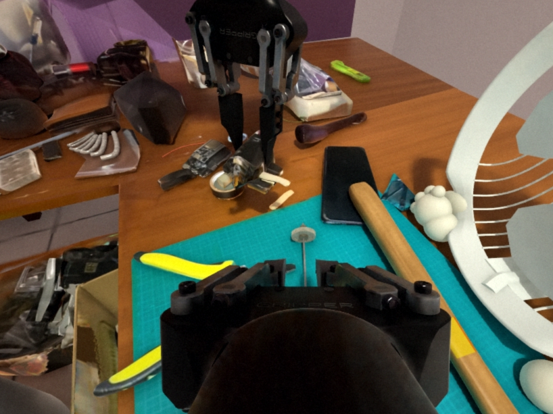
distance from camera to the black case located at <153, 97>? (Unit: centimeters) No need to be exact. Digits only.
42

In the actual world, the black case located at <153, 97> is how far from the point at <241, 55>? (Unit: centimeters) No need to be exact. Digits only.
27

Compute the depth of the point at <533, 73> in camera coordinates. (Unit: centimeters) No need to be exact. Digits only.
21

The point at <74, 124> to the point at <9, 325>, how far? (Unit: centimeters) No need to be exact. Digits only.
46

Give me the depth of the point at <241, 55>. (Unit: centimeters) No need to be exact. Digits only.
21

